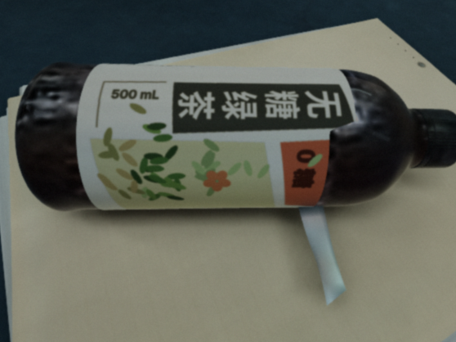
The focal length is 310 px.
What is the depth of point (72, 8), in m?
0.267
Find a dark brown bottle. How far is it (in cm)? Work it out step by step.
Position in the image: (255, 138)
Endpoints: (32, 79), (374, 198)
Size in the image = √((374 - 32)² + (198 - 79)²) = 362 px
True size ≈ 14.1 cm
Distance from the camera = focal length × true size / size in the image = 310 × 14.1 / 362 = 12.1 cm
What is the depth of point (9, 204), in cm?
15.6
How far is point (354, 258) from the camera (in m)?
0.150
